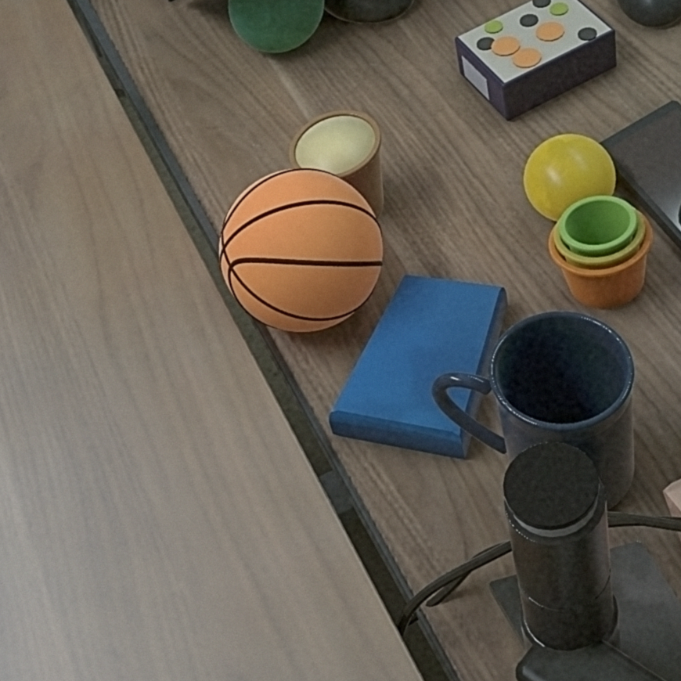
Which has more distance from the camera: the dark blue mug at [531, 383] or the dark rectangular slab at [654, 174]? dark rectangular slab
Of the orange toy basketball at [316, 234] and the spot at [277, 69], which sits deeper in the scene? spot at [277, 69]
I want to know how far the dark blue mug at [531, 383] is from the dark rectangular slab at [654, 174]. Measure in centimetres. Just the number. 23.3
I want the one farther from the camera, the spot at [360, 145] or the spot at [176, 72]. spot at [176, 72]
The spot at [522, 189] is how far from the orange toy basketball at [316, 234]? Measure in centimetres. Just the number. 20.1
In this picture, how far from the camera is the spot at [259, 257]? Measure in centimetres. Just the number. 87.0
